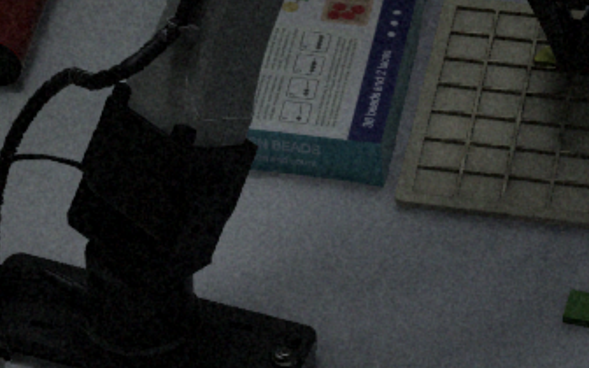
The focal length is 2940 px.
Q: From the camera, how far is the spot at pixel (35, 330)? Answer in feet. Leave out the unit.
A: 5.7
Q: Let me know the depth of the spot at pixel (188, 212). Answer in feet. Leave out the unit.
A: 5.4
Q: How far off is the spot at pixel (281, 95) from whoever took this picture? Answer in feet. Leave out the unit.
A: 6.1
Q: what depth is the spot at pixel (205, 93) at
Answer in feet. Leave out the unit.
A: 5.3
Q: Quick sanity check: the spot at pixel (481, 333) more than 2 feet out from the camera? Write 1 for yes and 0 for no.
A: 1
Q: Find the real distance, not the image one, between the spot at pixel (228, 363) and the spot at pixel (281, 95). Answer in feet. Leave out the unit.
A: 0.8
